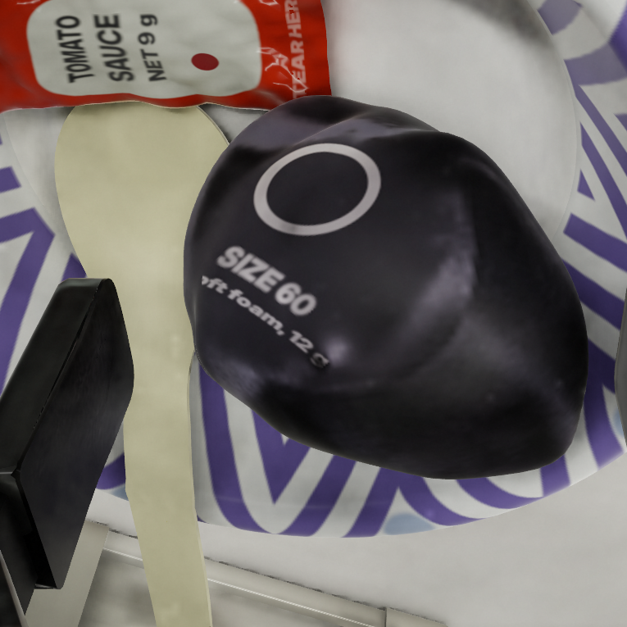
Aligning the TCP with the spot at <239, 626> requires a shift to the left.
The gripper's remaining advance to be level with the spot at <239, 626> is five centimetres.
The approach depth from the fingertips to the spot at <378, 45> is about three centimetres.
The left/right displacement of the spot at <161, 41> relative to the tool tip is three centimetres left.
